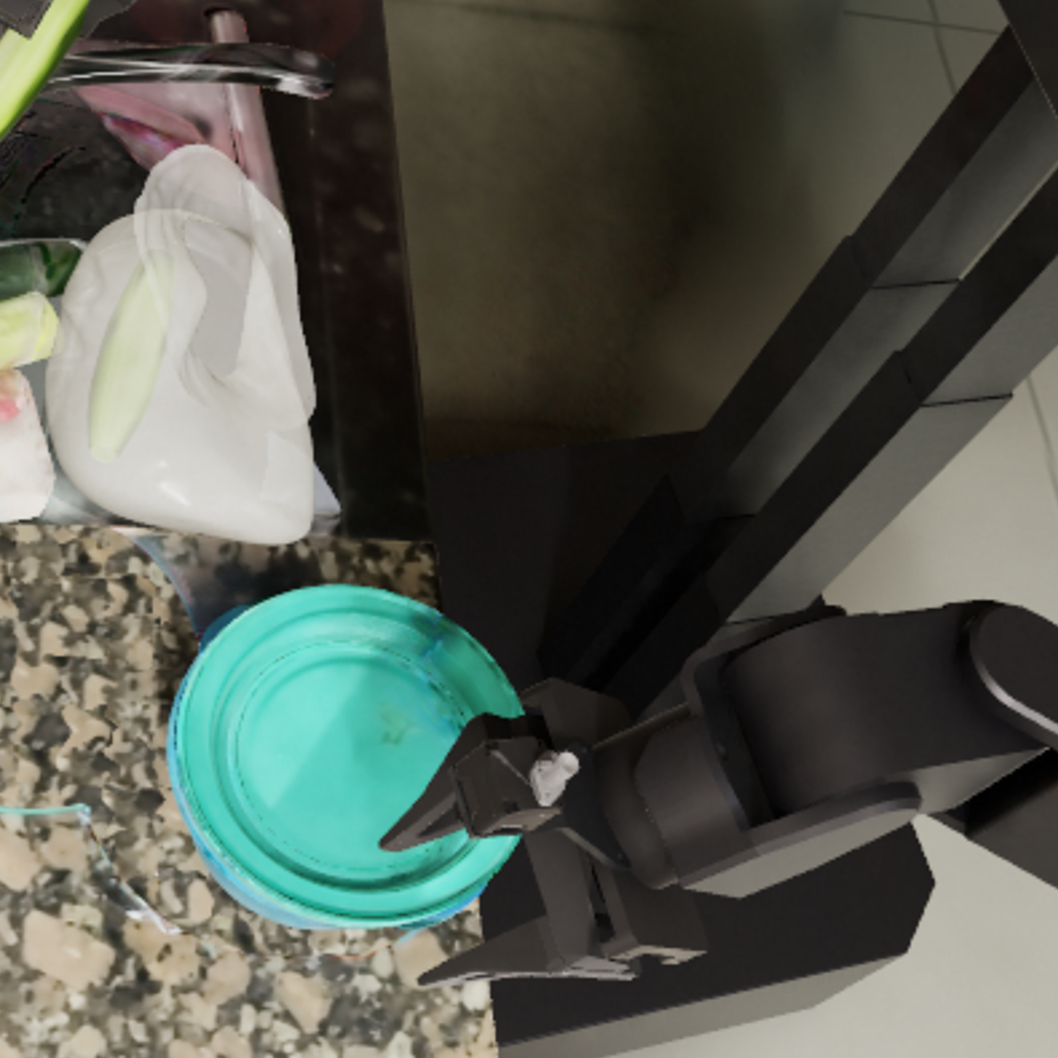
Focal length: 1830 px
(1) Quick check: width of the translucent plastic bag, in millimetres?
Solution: ~150 millimetres
